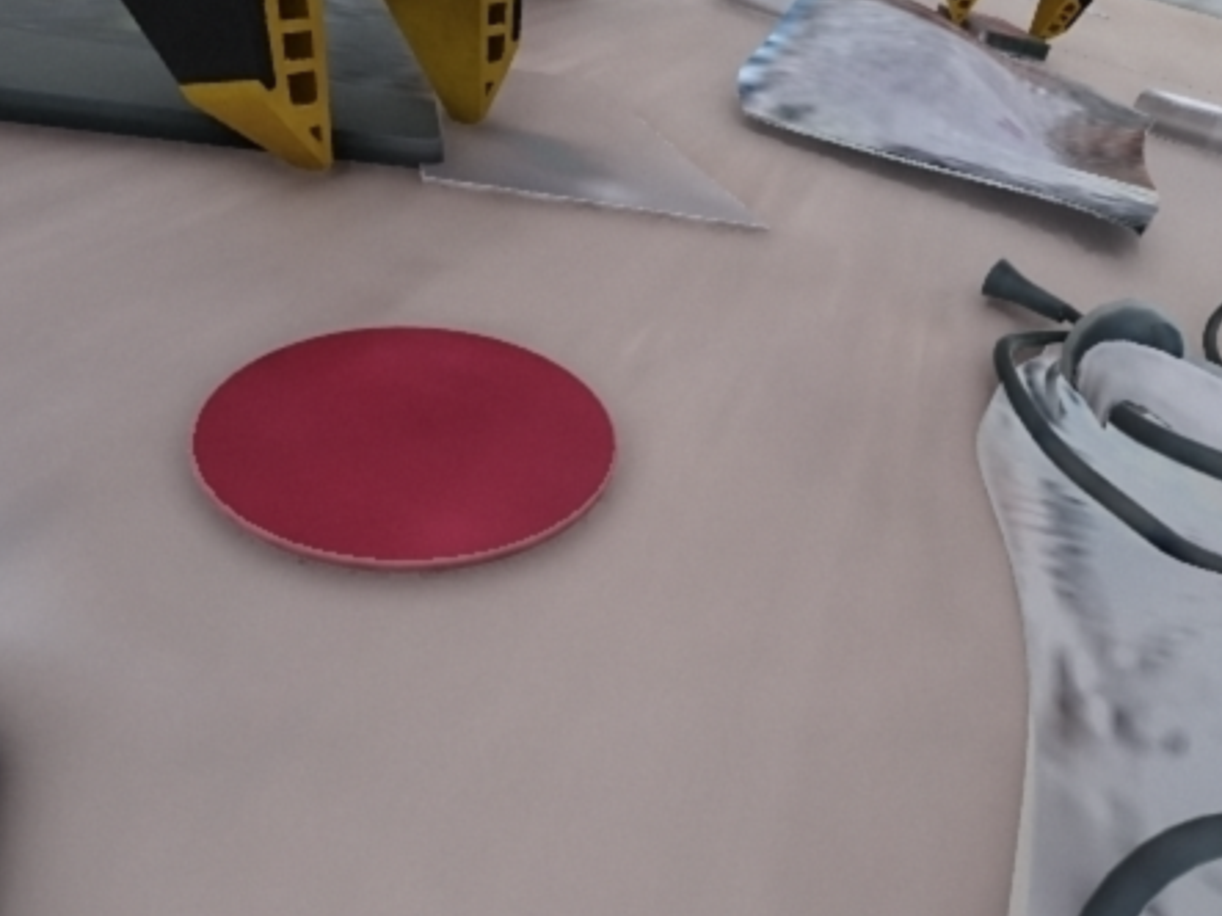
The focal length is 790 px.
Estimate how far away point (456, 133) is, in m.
0.32
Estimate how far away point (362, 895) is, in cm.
10.8
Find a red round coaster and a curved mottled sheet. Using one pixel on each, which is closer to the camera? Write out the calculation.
Red round coaster: at (304, 426), depth: about 16.9 cm
Curved mottled sheet: at (1074, 155), depth: about 46.6 cm
Compare the depths: 16.9 < 46.6
Closer: red round coaster
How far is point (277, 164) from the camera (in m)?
0.27
